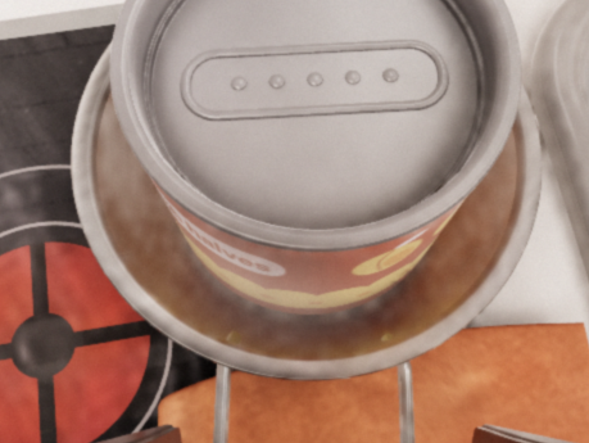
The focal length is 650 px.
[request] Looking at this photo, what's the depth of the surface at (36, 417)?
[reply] I'd say 0.149 m.
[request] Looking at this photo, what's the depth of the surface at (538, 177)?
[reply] I'd say 0.133 m.
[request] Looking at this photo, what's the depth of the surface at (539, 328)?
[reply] I'd say 0.150 m.
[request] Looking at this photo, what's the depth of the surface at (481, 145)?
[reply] I'd say 0.099 m.
